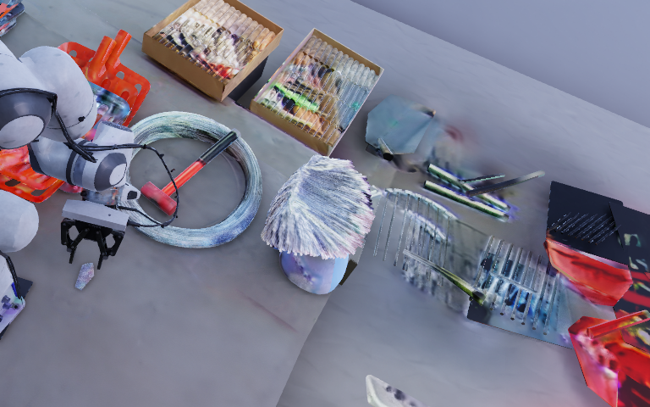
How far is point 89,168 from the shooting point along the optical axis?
1.222 m

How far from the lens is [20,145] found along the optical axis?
88.4 centimetres

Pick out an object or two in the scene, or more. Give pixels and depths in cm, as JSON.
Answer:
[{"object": "speckled lavender shard", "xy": [87, 268], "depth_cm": 146.4}]

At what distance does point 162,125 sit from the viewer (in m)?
1.732

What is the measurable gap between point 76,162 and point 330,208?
587 millimetres

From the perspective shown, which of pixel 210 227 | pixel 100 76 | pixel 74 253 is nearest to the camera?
pixel 74 253

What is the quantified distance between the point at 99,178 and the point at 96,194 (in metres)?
0.116

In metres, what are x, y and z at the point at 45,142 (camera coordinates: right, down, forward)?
(-0.549, -0.119, 1.191)

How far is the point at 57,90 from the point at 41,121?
0.085 m

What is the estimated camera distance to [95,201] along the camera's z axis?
1.339 meters

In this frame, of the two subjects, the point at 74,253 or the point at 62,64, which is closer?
the point at 62,64

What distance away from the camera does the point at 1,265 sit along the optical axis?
4.068 feet

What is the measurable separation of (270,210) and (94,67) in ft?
2.214

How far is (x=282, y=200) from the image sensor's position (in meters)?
1.504

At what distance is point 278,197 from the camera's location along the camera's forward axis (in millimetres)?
1547

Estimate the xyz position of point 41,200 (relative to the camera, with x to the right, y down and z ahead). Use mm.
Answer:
(-687, -7, 1468)

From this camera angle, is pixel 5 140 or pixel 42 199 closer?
pixel 5 140

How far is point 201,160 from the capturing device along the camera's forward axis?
1.703 m
